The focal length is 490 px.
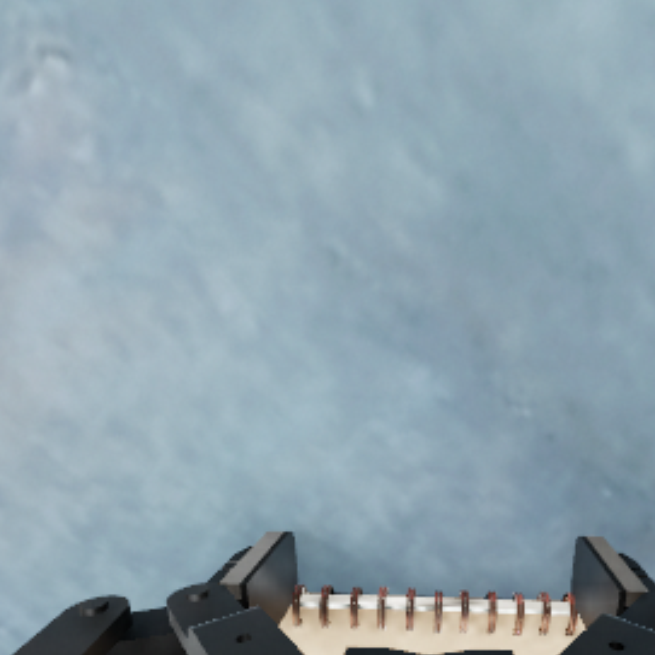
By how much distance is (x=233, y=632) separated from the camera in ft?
0.235

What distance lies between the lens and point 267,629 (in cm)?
7.1

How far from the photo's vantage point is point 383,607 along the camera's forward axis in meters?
0.120

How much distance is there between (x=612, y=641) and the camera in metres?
0.056
